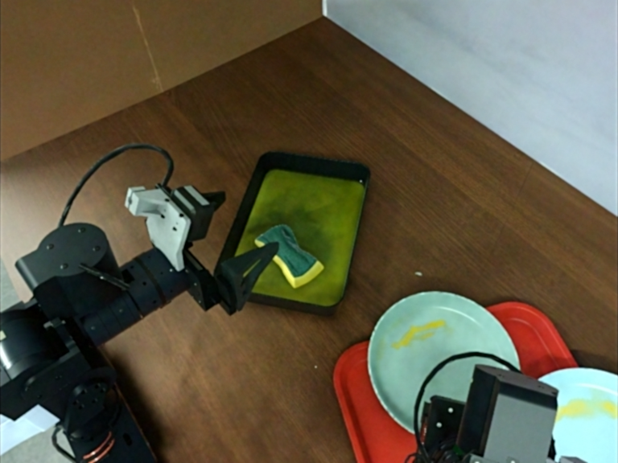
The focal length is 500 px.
please estimate depth for the point at (187, 63)
Report lengths in centimetres. Answer in JSON.
Answer: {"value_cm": 98.7}
Of the point at (105, 103) and the point at (596, 217), which one is farther from the camera? Answer in JSON.
Answer: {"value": "point at (105, 103)"}
Tell me how far into the scene the point at (579, 222) sits, measured from the camera. Report lengths in centimetres. Answer in JSON.
Answer: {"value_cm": 77.1}
